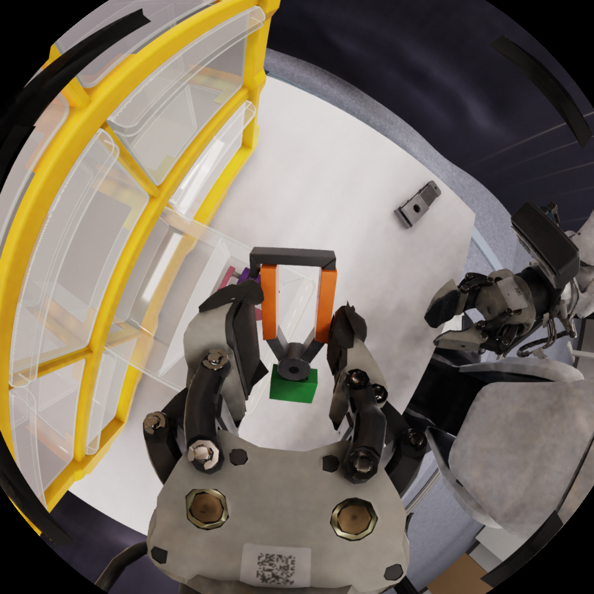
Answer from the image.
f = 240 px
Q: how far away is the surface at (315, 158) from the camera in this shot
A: Approximately 0.280 metres.
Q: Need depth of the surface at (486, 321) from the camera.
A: The camera is 0.182 metres from the surface at (486, 321).
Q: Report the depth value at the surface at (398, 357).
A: Looks like 0.304 metres.
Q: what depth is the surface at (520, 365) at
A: 0.238 metres, roughly.
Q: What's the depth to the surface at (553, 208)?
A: About 0.109 metres from the camera.
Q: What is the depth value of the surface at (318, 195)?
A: The depth is 0.281 metres.
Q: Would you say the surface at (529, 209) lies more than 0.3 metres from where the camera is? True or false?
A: False.
